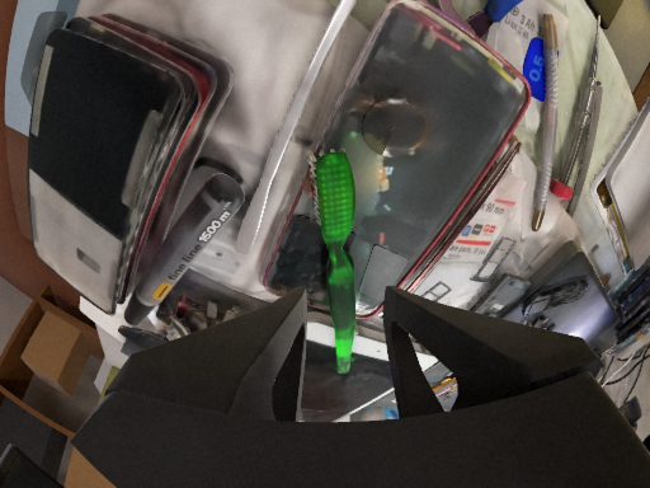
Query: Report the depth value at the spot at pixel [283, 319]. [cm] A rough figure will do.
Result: ~6 cm
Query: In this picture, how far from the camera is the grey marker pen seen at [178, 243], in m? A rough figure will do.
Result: ~0.12 m
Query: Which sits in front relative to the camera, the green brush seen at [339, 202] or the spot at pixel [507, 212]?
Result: The green brush seen at [339, 202]
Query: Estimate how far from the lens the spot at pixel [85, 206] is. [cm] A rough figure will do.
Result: ~10 cm
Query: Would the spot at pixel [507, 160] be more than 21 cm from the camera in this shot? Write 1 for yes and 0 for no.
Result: 0
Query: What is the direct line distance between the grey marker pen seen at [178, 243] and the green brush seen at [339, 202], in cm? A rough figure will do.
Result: ~8 cm
